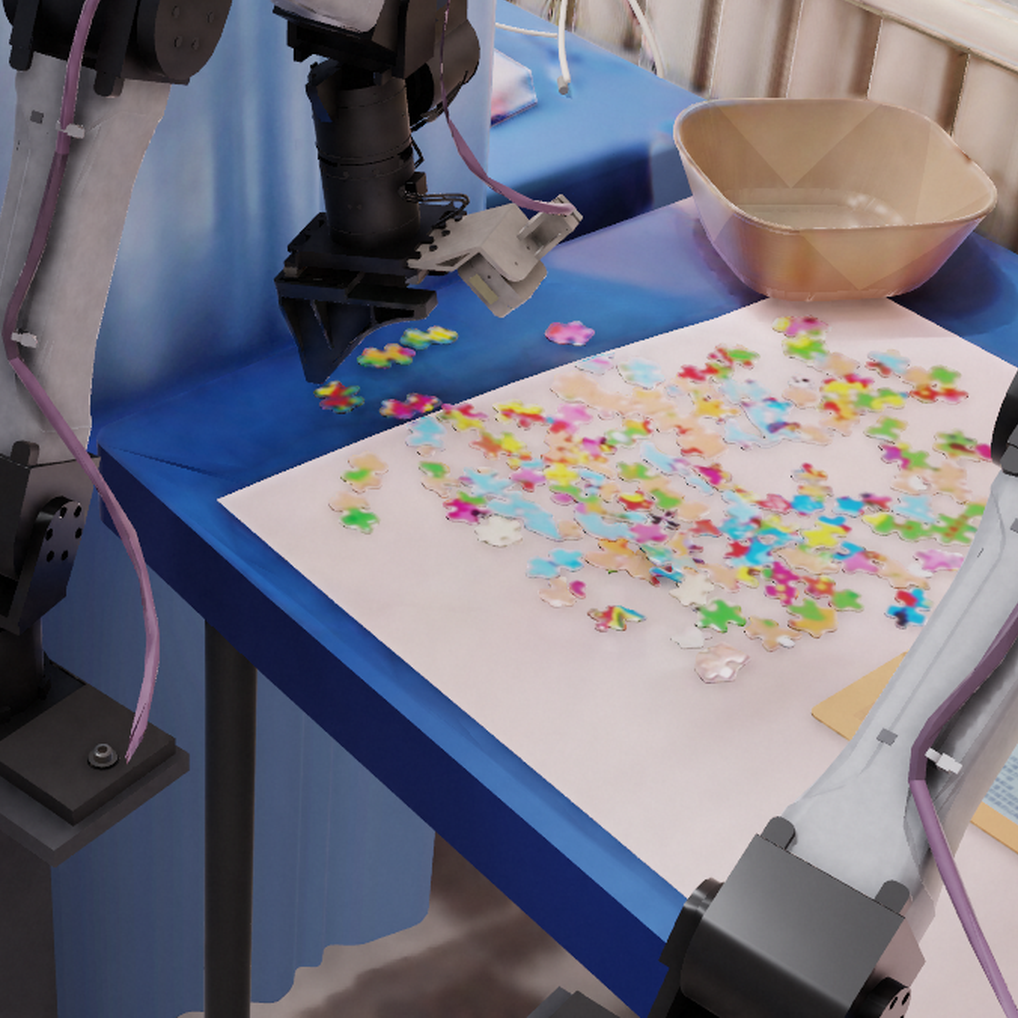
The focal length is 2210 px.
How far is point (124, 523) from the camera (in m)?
1.054
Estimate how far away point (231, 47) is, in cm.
137.7
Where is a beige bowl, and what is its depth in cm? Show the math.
Location: (822, 175)
Edges: (694, 199), (996, 199)
Size in pixels = 996 - 694 = 302 px
Physical size ≈ 20.4 cm
Distance from the camera = focal length · physical size / size in pixels = 2210 · 20.4 / 302 = 149.3 cm
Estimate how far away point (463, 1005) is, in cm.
196.1
